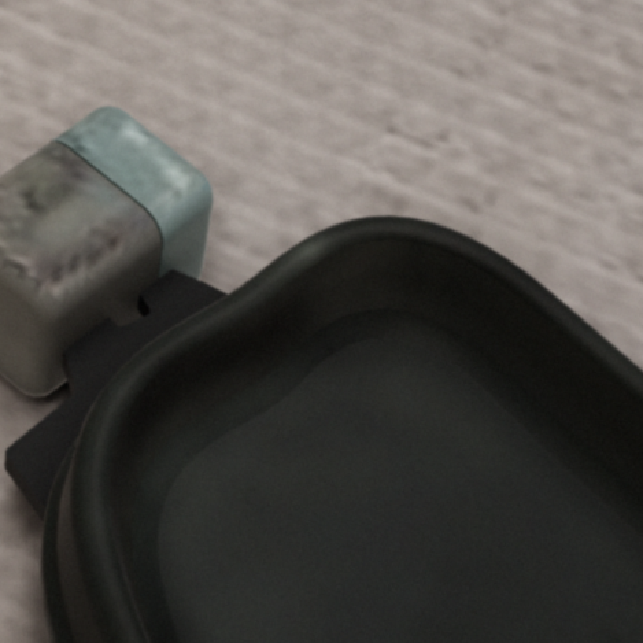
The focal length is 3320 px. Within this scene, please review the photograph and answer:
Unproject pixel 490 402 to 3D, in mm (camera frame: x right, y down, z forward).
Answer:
(23, 11, 457)

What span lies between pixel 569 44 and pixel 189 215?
0.290 feet

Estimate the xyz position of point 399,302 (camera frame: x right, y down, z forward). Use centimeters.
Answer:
(1.1, -0.3, 46.1)

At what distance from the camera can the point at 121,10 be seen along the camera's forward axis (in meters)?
0.520

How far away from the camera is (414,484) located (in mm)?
447

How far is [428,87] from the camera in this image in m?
0.518

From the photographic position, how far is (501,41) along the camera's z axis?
1.726ft

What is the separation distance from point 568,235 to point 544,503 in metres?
0.066

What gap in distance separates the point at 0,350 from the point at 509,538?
0.078 meters

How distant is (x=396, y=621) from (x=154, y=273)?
6.7cm

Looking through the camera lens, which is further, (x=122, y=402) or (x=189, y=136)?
(x=189, y=136)

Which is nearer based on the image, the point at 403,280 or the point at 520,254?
the point at 403,280

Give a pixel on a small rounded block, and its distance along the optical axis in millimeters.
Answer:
[185,222], 468 millimeters

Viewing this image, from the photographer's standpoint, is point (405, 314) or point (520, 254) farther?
point (520, 254)

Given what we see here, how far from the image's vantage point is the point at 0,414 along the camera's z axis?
0.469 m

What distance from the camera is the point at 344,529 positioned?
17.38 inches

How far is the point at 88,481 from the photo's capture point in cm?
42.4

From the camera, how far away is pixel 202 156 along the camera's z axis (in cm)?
50.3
